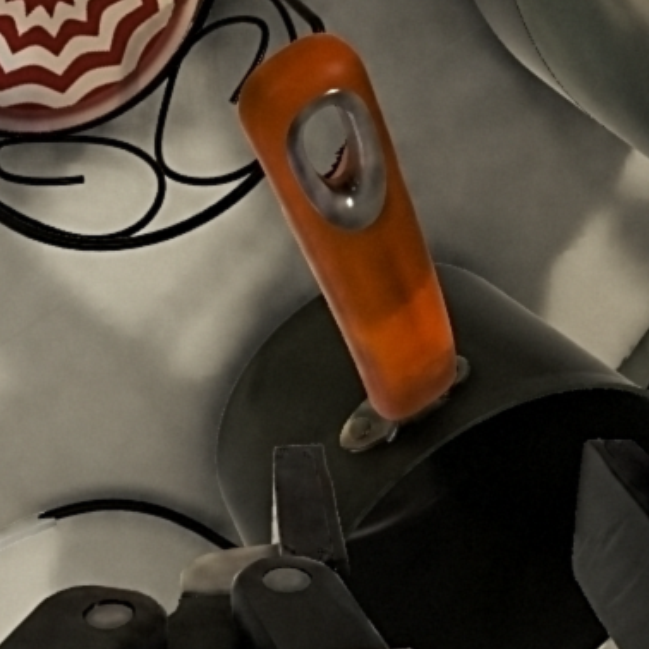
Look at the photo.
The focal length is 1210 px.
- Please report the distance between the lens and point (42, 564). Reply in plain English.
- 49.4 cm from the camera.
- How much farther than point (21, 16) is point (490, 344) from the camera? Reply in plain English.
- It's 8.1 cm deeper.
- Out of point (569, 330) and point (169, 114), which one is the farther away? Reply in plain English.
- It would be point (569, 330).
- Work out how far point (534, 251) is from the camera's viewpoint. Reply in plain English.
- That's 53.0 cm.
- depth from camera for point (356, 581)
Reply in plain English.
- 54.6 cm.
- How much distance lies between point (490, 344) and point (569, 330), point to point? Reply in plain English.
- roughly 14.5 cm
